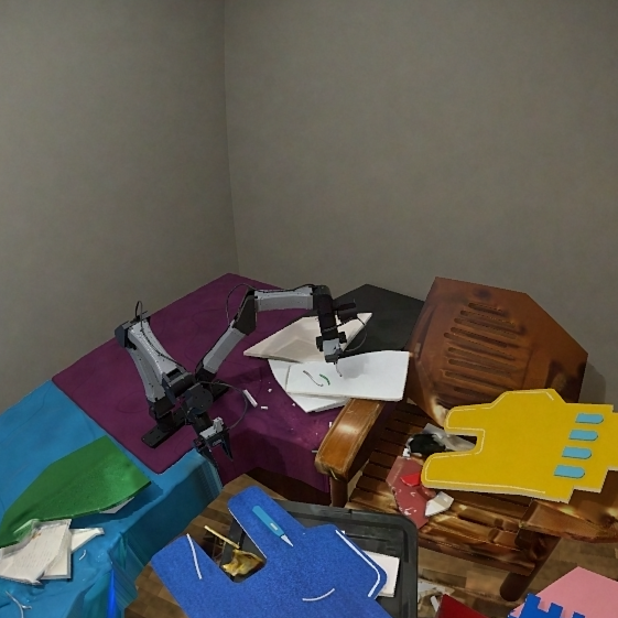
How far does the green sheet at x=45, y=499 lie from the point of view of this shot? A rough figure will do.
1.1 m.

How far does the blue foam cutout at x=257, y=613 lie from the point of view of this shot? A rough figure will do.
0.9 m.

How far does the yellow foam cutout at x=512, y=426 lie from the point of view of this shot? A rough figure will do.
1.3 m.

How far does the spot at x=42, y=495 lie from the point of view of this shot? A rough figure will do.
1.1 m.

